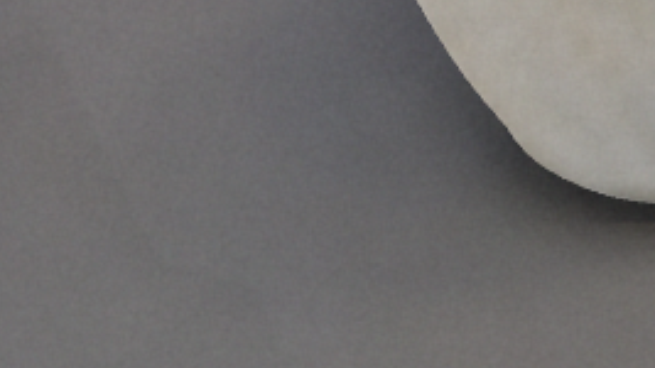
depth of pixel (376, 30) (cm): 40.9
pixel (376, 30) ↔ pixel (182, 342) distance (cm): 4.8
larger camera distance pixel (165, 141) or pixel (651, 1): pixel (165, 141)
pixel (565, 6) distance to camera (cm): 34.9
